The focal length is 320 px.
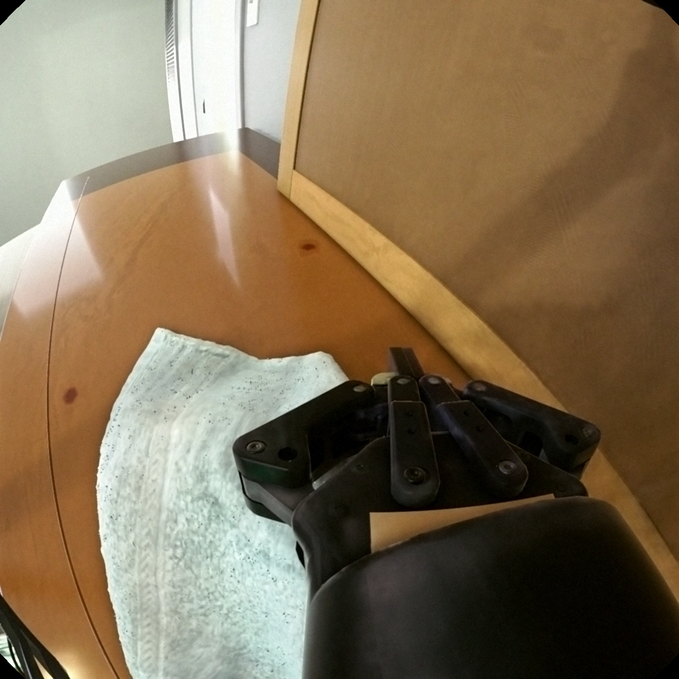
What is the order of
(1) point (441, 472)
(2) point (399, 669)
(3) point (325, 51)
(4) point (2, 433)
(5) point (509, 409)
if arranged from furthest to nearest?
(3) point (325, 51) → (4) point (2, 433) → (5) point (509, 409) → (1) point (441, 472) → (2) point (399, 669)

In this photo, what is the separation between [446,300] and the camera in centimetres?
21.6

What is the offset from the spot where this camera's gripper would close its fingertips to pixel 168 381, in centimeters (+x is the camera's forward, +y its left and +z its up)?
(0.9, 14.0, -1.3)

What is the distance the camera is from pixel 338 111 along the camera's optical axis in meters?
0.24

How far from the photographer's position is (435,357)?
0.23 metres

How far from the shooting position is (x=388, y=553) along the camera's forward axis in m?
0.04

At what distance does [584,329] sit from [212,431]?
0.20m

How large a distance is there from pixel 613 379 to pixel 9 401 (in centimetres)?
42.5

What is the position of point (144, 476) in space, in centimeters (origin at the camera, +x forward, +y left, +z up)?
(12.4, 9.4, -6.6)

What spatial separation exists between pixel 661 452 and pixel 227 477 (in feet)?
0.74

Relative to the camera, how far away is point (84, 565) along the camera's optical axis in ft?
0.35

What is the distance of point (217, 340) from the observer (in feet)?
0.73

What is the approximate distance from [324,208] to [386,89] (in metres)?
0.14

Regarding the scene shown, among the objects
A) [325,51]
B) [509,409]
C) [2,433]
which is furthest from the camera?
[325,51]

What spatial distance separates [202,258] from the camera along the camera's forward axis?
285mm

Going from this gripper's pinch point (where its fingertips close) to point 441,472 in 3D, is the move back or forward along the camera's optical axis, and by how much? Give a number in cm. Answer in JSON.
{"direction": "back", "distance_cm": 9.2}

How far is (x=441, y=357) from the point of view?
229 mm

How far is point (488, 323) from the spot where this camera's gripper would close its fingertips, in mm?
73

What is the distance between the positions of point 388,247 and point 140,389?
0.21 metres

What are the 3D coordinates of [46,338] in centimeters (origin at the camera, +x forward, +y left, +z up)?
(20.5, 26.7, 0.1)

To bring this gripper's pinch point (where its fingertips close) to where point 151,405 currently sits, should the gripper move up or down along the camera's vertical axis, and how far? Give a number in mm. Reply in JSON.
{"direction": "down", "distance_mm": 23}

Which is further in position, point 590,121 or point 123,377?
point 123,377

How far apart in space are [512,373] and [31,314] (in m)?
0.44

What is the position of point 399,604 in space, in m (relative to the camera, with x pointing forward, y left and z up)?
(0.031, -0.008, -0.035)

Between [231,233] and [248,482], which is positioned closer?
[248,482]

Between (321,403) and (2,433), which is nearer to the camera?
(321,403)

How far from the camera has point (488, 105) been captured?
0.443ft
